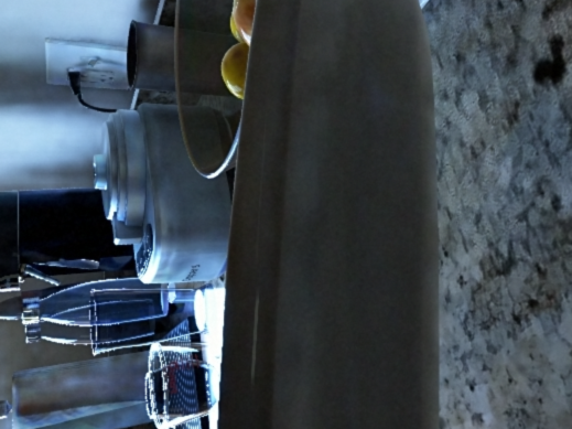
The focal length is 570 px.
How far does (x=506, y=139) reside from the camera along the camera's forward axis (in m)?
0.339

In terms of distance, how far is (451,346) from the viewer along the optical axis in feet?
1.301

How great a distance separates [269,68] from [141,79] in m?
0.765

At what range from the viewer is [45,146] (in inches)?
46.12

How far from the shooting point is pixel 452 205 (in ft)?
1.280

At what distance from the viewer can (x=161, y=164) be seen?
2.495ft

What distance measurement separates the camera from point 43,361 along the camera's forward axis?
1424 millimetres

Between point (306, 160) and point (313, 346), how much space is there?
0.019 meters

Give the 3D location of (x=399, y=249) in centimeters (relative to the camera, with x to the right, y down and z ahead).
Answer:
(1.7, 0.5, 8.1)

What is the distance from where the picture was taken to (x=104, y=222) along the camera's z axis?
101.0cm

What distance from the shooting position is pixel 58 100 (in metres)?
1.018

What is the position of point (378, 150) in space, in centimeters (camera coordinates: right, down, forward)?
(1.4, -0.9, 8.3)

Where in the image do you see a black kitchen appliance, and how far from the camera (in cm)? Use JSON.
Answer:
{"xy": [72, 229], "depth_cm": 98.8}

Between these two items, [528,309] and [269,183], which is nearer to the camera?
[269,183]

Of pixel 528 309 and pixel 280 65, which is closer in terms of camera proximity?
pixel 280 65

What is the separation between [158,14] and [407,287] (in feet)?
2.644

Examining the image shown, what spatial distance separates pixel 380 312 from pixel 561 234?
0.266 metres
